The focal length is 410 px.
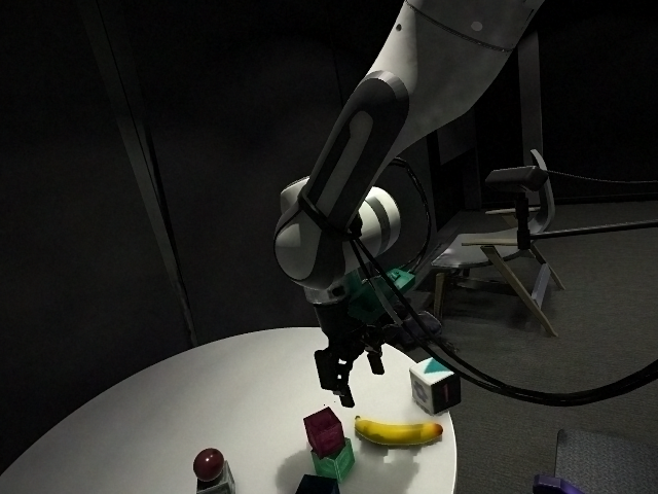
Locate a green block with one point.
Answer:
[341,464]

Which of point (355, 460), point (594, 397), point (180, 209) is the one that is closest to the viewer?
point (594, 397)

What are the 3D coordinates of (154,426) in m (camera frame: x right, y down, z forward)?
(-0.417, 0.430, 0.978)

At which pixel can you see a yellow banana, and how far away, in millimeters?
[409, 434], 765 millimeters

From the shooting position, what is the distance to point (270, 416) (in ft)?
3.07

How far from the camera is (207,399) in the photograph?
3.426 feet

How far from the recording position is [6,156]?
1.09 metres

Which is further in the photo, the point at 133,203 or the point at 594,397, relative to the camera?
the point at 133,203

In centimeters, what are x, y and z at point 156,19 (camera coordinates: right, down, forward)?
(-60.2, -79.6, 142.8)

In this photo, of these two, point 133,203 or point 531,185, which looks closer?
point 531,185

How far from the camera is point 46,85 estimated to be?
1.17 m

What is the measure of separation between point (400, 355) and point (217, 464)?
1.771 feet

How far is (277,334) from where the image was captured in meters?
1.32

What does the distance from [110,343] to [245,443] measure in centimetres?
70.0

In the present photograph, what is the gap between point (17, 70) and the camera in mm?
1108

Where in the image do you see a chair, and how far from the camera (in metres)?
(469,243), 2.416 metres

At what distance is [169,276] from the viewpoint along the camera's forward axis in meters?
1.53

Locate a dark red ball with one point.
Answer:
(210, 460)

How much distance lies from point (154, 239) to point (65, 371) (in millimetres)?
488

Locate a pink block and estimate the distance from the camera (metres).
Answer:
[319,436], 0.705 metres

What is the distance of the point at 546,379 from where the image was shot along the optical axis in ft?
6.57

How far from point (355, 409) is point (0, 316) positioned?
0.95m
